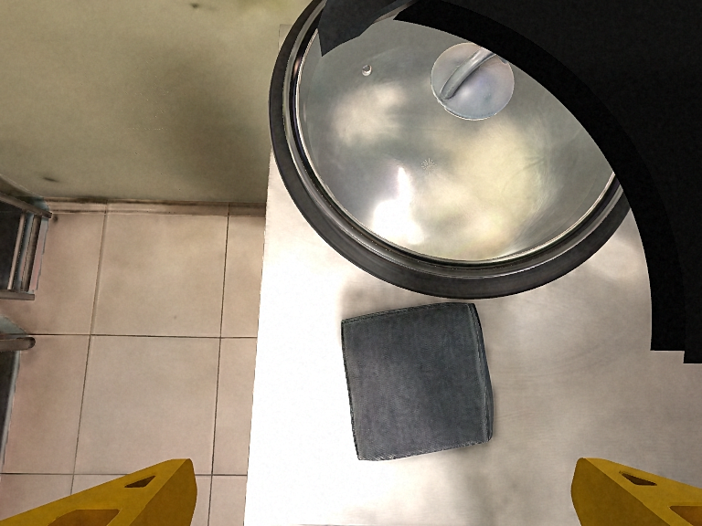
camera range gap the blue-grey cloth at x=444, y=378 over point x=292, y=111 (metres) = 0.077
lens-to-point x=292, y=71 distance (metres) = 0.303
point x=530, y=445 camera distance (metres) = 0.379
point x=346, y=352 depth from viewpoint (metres) = 0.382
point x=321, y=468 camera depth (metres) = 0.372
